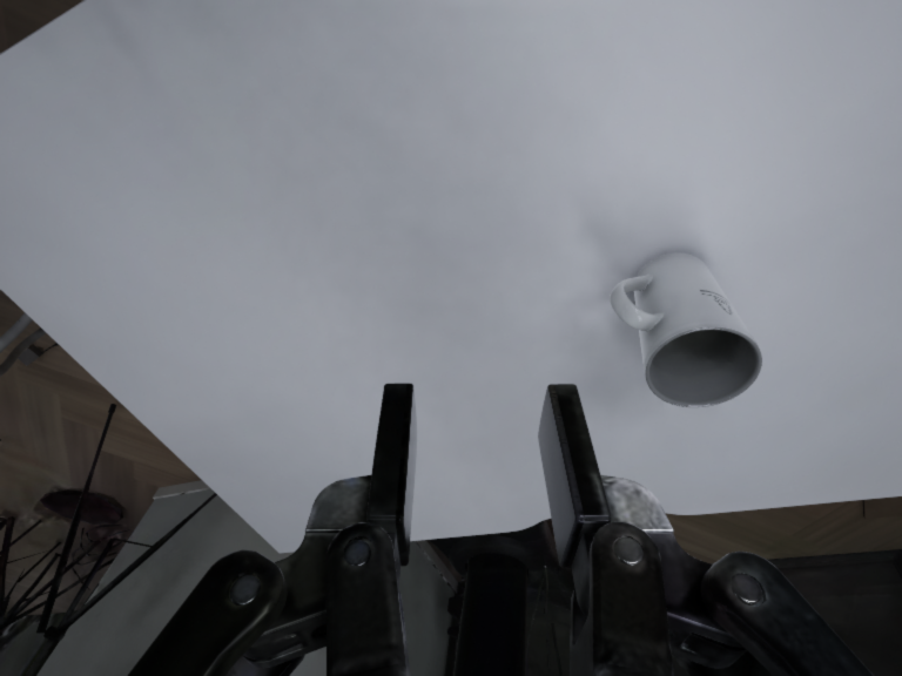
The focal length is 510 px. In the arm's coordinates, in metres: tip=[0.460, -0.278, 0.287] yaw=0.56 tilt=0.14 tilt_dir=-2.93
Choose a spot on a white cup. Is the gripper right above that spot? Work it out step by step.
White cup: pixel (707, 345)
Going straight down, the gripper lands at: (520, 79)
Offset right in the picture ≈ 0.186 m
Offset up in the picture ≈ -0.199 m
Picture right, in the arm's axes = (cos(yaw), sin(yaw)) = (cos(0.56), sin(0.56)) = (0.847, 0.531)
Picture up, in the arm's axes = (-sin(yaw), cos(yaw)) = (-0.531, 0.847)
Move = offset right × picture right + offset up × picture up = 0.186 × (0.847, 0.531) + (-0.199) × (-0.531, 0.847) = (0.263, -0.070) m
Target = tip + move = (0.460, -0.278) + (0.263, -0.070) = (0.723, -0.348) m
Distance to move = √(0.263² + (-0.070)²) = 0.272 m
Lined up (within 0.02 m)? 0.272 ≥ 0.02, so no
